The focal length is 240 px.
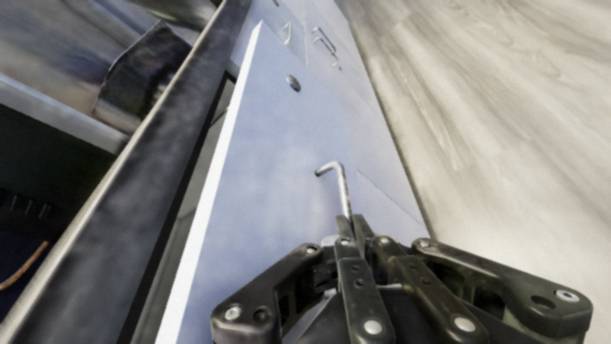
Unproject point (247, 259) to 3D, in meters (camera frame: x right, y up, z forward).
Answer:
(-0.029, -0.044, 0.120)

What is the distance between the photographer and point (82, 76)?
269mm

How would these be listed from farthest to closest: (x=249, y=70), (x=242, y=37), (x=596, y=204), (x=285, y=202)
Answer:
(x=596, y=204) → (x=242, y=37) → (x=249, y=70) → (x=285, y=202)

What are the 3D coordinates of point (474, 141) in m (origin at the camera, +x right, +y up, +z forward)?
(0.627, 0.112, 0.877)

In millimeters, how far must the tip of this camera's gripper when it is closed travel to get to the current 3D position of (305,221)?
30

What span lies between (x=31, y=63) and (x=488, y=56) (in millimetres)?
1359

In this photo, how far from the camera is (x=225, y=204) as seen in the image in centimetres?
12.5

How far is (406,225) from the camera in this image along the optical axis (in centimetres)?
60.3

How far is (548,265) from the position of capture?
0.603 meters

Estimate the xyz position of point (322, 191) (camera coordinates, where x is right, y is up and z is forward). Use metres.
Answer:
(0.015, -0.017, 0.209)

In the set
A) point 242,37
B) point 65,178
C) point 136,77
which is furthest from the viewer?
point 242,37

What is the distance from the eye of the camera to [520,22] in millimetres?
977

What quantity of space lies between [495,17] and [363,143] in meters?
1.040

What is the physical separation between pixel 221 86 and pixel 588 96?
104.6 centimetres

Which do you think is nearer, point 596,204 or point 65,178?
point 65,178

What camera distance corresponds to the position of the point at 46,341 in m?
0.099

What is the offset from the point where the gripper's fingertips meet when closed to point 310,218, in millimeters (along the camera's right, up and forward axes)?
(-26, 5, 9)

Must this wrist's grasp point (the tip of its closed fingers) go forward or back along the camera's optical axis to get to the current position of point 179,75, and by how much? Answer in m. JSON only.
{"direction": "forward", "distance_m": 0.060}

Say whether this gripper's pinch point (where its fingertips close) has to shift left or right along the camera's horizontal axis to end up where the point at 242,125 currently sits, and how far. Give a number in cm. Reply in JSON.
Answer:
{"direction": "left", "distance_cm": 7.4}

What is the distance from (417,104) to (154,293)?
122.2 centimetres

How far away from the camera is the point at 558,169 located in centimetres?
67.6

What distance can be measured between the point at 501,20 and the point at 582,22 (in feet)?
0.950

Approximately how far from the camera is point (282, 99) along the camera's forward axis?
231 millimetres

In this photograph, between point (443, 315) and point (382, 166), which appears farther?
point (382, 166)

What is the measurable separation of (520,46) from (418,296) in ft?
4.236

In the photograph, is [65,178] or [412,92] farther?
[412,92]

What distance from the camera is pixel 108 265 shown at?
0.411ft
